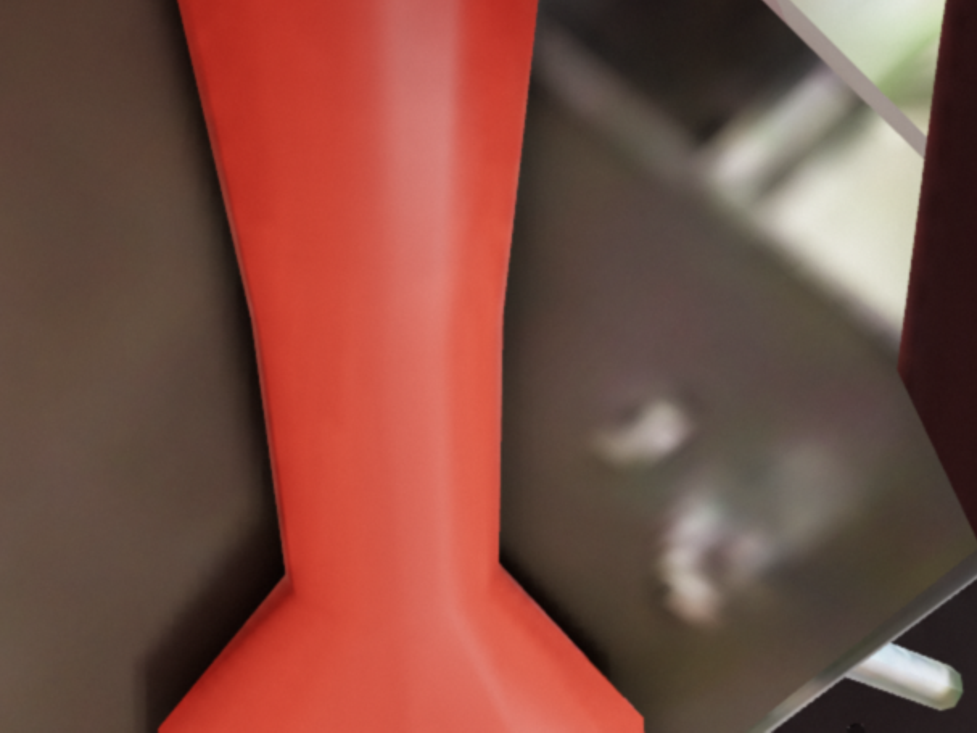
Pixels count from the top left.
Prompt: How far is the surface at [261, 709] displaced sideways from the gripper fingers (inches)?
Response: 0.4 to the left

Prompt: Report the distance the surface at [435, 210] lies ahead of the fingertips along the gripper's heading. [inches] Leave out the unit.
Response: 0.4

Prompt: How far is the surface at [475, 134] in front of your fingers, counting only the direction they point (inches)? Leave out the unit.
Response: 0.4

